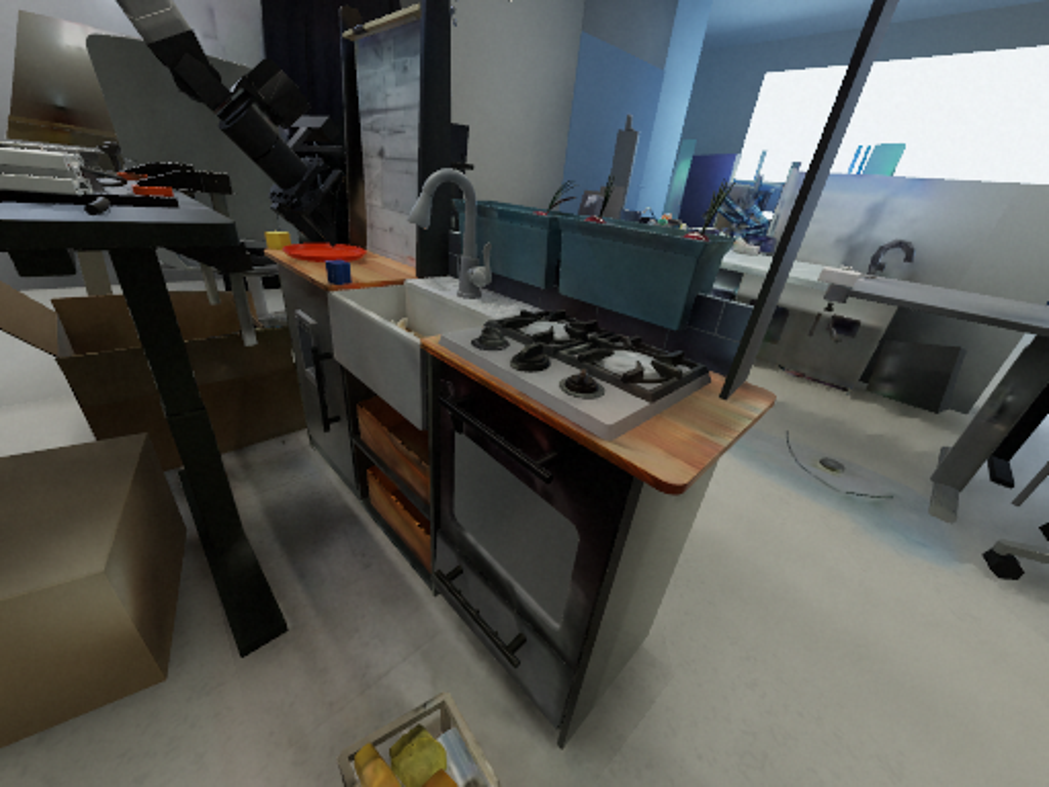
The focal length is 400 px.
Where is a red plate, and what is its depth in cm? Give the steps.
Location: (308, 251)
Edges: (285, 253), (366, 253)
Apparent size = 366 − 285 = 81 px
Physical size ≈ 19.0 cm
Depth = focal length × physical size ÷ apparent size = 400 × 19.0 ÷ 81 = 93.8 cm
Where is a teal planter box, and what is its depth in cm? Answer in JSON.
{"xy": [666, 263], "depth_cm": 52.6}
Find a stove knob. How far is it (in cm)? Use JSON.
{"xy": [537, 359], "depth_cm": 46.9}
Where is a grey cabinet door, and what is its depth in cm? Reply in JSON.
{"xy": [334, 431], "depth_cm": 101.2}
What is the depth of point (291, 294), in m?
0.961
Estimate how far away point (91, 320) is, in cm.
111.1
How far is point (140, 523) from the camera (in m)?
0.673
